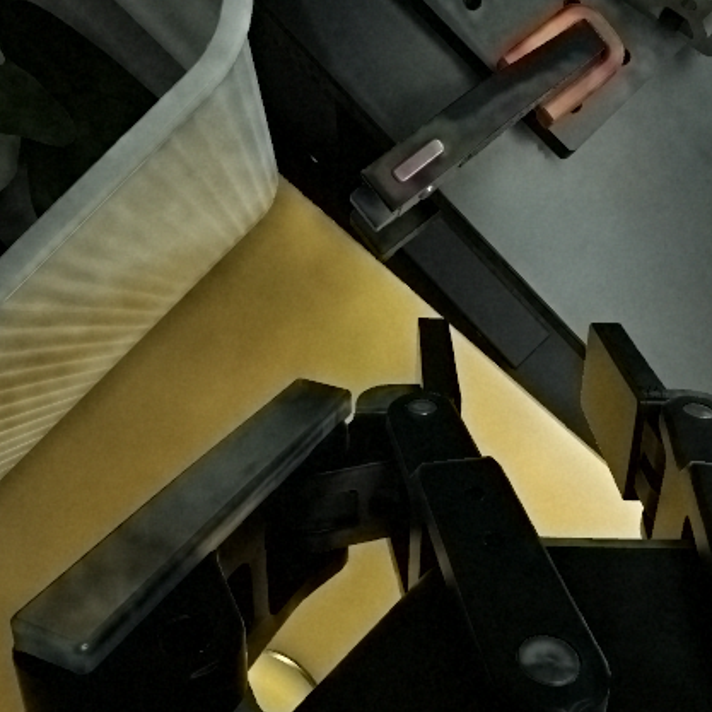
Which one is more distant from the lens: the surface at x=137, y=577 or the surface at x=152, y=282?
1) the surface at x=137, y=577
2) the surface at x=152, y=282
Answer: 2
What's farther from the viewpoint: the surface at x=463, y=270 or the surface at x=385, y=439?
1) the surface at x=463, y=270
2) the surface at x=385, y=439
Answer: 1
depth from camera for the surface at x=265, y=396
1) 4.6 inches
2) 7.2 inches
3) 11.4 inches
4) 18.1 inches
Answer: 3
So how far away from us is the surface at x=274, y=130 in this picture?
1) 9.4 inches
2) 40.6 inches
3) 19.5 inches
Answer: 2
Give the depth of the surface at x=644, y=55 relative to the camera.
1) 21.1 inches
2) 10.2 inches
3) 14.6 inches
Answer: 2
If I drew a straight line from the surface at x=274, y=130 to the surface at x=137, y=577, how long would it be?
1) 39.7 inches
2) 123.5 inches
3) 70.0 inches
4) 218.0 inches
Answer: 1
